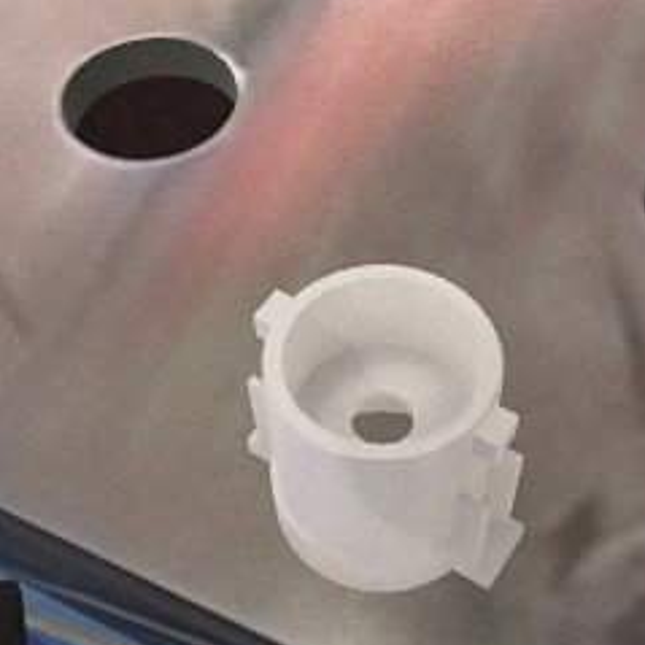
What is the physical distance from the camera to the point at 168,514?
186mm

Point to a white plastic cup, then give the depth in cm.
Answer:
[398, 349], 17.3 cm

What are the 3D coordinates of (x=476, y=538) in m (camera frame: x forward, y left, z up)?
(0.161, -0.024, -0.034)

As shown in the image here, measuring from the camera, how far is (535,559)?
0.581ft

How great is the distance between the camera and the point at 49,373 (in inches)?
8.09

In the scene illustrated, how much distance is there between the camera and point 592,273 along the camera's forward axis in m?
0.214

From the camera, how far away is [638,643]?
0.167 m

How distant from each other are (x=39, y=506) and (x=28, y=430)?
16 millimetres

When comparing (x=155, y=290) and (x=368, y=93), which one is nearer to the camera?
(x=155, y=290)

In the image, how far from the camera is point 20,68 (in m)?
0.258

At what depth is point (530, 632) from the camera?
0.169 metres

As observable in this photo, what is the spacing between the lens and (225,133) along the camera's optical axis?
0.243 metres

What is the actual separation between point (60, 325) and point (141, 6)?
97 millimetres

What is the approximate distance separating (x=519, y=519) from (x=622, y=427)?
28 millimetres

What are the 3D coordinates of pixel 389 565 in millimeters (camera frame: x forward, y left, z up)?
(166, -11, -39)

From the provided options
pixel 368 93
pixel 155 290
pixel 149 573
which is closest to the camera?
pixel 149 573

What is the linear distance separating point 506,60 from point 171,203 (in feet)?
0.284
